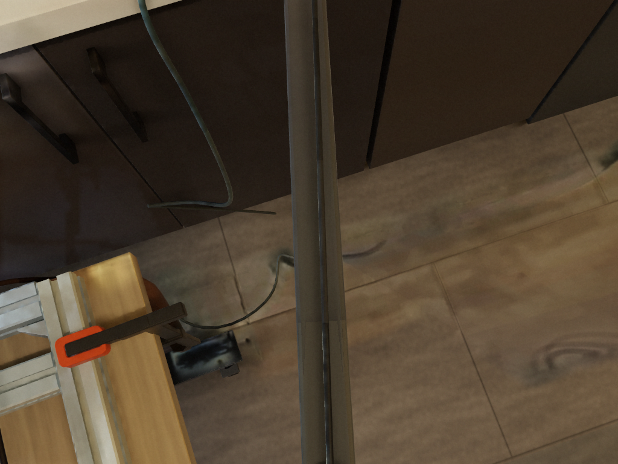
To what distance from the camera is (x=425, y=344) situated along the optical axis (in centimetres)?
132.2

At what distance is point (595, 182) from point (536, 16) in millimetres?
642

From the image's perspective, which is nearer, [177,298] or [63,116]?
[63,116]

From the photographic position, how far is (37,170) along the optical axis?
876 mm

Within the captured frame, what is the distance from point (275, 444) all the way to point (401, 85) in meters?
0.81

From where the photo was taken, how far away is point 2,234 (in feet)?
3.41

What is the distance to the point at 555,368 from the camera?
129.9cm

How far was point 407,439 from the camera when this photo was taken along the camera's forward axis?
1.26 m

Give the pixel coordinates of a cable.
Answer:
(181,86)

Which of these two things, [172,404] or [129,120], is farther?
[129,120]

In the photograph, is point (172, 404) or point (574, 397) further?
point (574, 397)

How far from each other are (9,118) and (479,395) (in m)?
1.07

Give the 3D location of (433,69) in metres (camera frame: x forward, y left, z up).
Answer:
(0.983, -0.214, 0.279)

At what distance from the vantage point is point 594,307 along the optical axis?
1.33m

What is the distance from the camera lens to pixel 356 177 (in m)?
1.44

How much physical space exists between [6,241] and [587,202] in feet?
4.26

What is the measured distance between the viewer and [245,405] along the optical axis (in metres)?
1.29

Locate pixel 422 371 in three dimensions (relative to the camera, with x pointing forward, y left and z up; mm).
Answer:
(1305, -258, -317)
